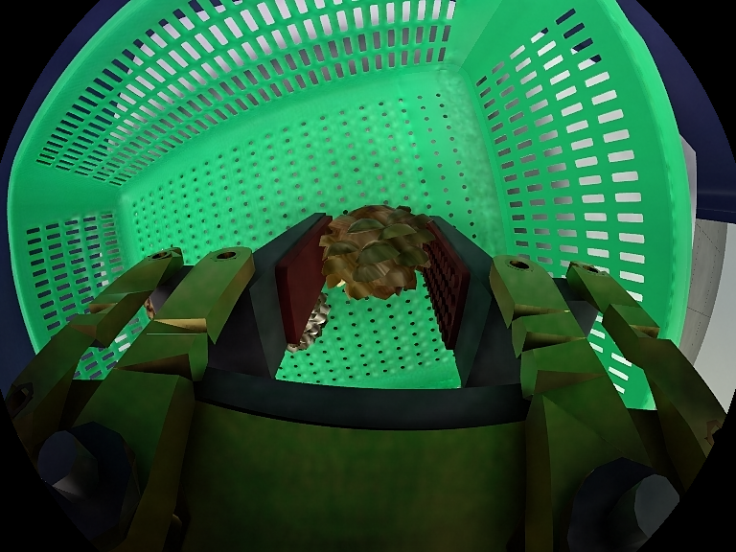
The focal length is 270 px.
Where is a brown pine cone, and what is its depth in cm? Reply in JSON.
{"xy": [370, 259], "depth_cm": 7.4}
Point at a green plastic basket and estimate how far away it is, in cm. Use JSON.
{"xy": [494, 27], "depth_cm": 7.8}
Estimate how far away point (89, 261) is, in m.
0.118
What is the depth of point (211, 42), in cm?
6.7
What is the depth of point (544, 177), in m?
0.098
